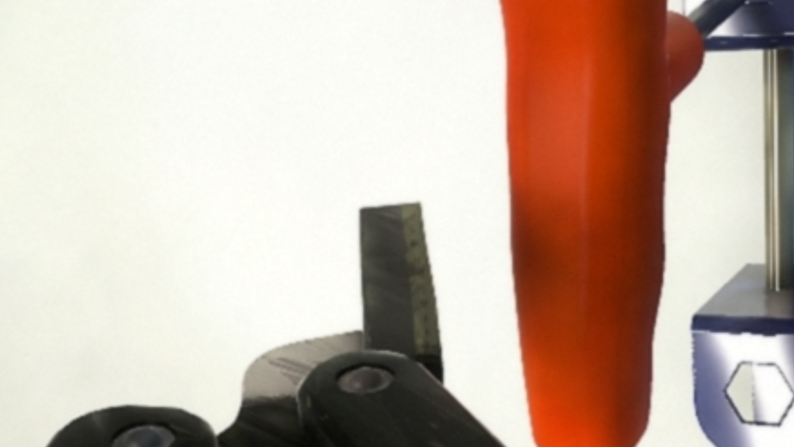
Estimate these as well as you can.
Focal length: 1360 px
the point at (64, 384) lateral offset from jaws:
0.117 meters left
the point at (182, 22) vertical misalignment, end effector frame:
0.029 meters down
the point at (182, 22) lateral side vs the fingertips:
left
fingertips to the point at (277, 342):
0.053 meters left / 0.108 meters down / 0.175 meters forward
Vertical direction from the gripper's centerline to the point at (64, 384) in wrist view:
down
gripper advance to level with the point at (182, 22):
0.207 meters
